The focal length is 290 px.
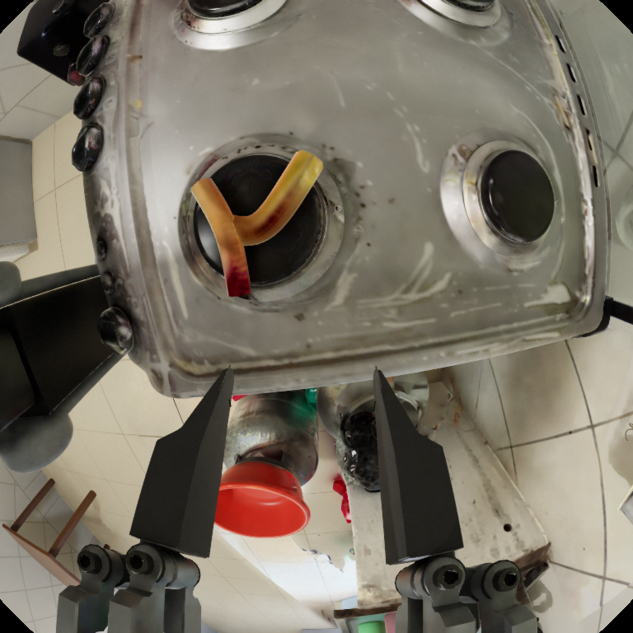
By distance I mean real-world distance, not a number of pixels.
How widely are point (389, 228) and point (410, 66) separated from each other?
150 mm

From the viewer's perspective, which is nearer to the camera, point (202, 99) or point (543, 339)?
point (202, 99)

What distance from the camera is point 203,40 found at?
16.1 centimetres

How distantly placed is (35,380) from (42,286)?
14.2 cm

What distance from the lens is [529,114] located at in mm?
178

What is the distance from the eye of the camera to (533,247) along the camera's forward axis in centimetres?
20.2

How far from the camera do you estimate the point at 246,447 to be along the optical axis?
86.5 cm

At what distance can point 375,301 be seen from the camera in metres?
0.232

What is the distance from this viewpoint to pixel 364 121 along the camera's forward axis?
0.627 feet

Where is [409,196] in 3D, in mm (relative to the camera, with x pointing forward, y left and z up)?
(208, -73, 94)

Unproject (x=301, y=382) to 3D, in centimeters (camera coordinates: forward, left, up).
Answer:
(24.5, 1.3, -5.7)

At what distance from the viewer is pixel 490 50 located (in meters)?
0.160

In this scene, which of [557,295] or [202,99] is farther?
[557,295]

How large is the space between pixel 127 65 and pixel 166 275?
21.7cm

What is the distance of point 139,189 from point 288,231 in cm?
14.4

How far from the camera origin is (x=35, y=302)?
0.268m
